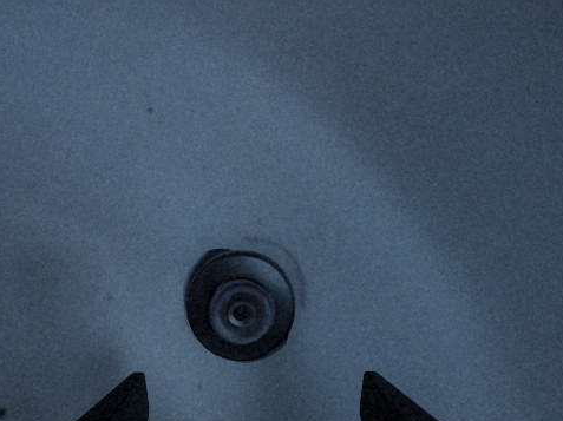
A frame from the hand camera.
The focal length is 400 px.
From the fingertips, the distance to the round metal drain stopper comes to 6.1 cm.
